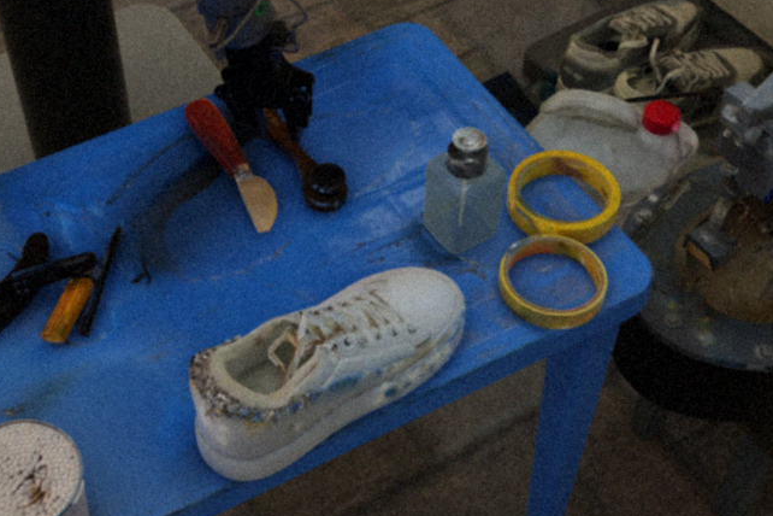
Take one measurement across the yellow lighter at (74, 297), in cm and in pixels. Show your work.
Actual span: about 7.6 cm
Opposite edges: (50, 342), (89, 270)
Apparent span = sqrt((89 - 50)^2 + (342 - 270)^2) = 82 px
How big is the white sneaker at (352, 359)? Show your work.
Actual span: about 25.3 cm
Opposite edges: (195, 430), (464, 310)
Apparent span = sqrt((464 - 195)^2 + (430 - 310)^2) = 295 px
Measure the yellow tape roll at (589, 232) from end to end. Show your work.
Actual span: about 10.2 cm
Opposite edges: (508, 186), (620, 204)
Apparent span = sqrt((620 - 508)^2 + (204 - 186)^2) = 113 px
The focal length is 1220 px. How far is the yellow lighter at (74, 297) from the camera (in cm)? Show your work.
Depth = focal length * actual span / apparent span = 1220 * 7.6 / 82 = 113.1 cm
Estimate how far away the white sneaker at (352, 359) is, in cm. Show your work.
Depth = focal length * actual span / apparent span = 1220 * 25.3 / 295 = 104.6 cm
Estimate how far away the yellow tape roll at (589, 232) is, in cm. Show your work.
Depth = focal length * actual span / apparent span = 1220 * 10.2 / 113 = 110.1 cm
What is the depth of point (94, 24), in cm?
135.6
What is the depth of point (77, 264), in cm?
109.5
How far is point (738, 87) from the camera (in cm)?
109.2
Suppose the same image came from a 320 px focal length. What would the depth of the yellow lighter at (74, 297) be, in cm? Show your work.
Depth = focal length * actual span / apparent span = 320 * 7.6 / 82 = 29.7 cm
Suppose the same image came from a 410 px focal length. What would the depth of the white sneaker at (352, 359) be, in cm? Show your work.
Depth = focal length * actual span / apparent span = 410 * 25.3 / 295 = 35.2 cm
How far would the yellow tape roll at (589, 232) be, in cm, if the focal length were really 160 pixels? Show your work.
Depth = focal length * actual span / apparent span = 160 * 10.2 / 113 = 14.4 cm
